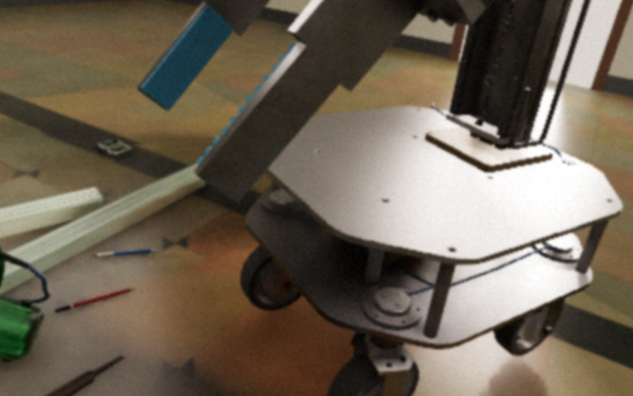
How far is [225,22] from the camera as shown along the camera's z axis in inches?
9.15

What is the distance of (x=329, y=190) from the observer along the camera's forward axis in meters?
0.76

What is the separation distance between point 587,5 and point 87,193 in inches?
49.75

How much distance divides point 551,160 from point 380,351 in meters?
0.51

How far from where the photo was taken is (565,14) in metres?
0.86

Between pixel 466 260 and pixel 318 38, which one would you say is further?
pixel 466 260

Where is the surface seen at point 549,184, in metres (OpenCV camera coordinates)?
(0.402, -0.024, 0.862)

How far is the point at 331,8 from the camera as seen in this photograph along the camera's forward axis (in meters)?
0.14

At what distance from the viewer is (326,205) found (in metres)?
0.72

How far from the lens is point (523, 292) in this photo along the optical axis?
0.82 metres

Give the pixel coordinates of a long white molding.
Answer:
(114,222)

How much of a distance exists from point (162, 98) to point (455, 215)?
0.57 meters

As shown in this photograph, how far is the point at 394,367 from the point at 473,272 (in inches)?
8.69

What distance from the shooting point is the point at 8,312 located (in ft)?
2.98

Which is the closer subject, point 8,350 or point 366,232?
point 366,232

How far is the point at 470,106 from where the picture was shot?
3.200 feet

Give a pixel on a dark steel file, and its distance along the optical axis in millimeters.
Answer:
(59, 393), 884 millimeters

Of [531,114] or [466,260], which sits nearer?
[466,260]

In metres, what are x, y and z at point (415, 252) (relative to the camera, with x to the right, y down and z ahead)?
(0.125, 0.069, 0.638)
